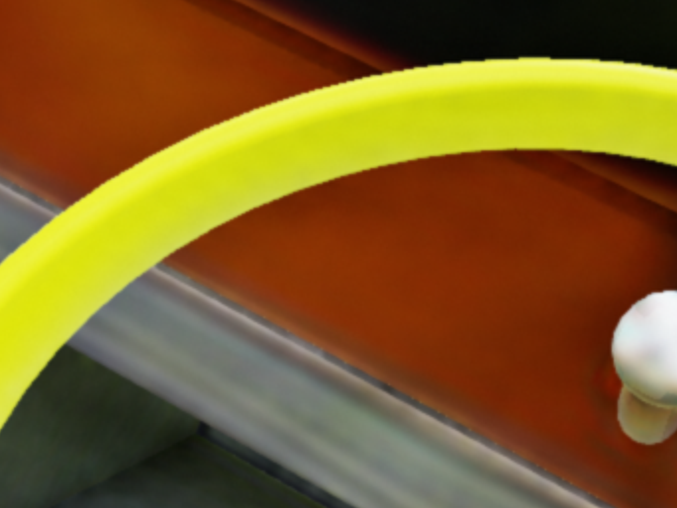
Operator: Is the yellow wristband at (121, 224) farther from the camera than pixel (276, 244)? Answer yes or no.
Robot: No.
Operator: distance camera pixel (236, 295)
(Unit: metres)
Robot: Around 0.115 m.
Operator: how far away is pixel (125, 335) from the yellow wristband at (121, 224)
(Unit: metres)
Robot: Around 0.052 m.
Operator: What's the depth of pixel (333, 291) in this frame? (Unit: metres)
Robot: Around 0.111 m.
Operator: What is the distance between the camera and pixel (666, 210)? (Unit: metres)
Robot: Around 0.098 m.
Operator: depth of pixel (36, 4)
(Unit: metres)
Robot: Around 0.120 m.
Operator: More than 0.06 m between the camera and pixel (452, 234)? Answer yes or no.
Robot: Yes.
